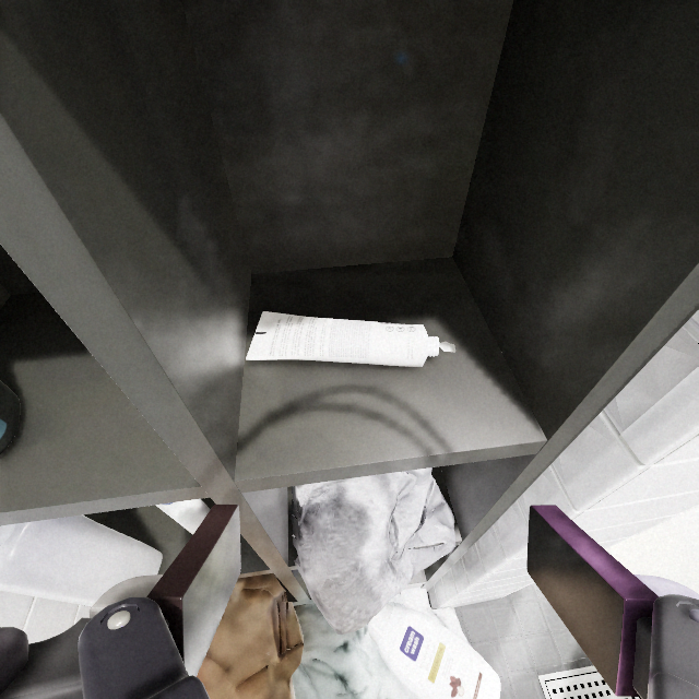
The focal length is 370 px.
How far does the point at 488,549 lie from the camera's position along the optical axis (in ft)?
1.313

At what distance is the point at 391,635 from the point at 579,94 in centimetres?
71.5

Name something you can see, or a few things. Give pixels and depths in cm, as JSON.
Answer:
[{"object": "tube", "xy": [289, 341], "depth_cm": 26.5}, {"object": "grey cloth", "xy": [371, 548], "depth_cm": 33.9}]

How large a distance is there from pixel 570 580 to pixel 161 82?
229 millimetres

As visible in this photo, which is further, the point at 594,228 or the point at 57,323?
the point at 57,323

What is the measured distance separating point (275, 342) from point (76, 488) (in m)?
0.146

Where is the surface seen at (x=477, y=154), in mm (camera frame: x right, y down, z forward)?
(100, -151, 285)

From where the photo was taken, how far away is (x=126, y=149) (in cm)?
12.2

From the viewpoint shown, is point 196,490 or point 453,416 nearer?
point 196,490

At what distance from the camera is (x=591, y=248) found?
0.178 metres

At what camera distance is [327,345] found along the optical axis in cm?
25.6

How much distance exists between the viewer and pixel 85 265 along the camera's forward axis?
3.89 inches

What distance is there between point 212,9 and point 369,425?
0.848 feet

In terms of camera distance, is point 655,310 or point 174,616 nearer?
point 174,616

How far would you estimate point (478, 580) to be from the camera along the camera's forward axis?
447 millimetres

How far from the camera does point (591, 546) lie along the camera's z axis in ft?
0.283

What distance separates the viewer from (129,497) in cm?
21.1

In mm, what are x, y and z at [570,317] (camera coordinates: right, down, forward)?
(119, -17, 198)
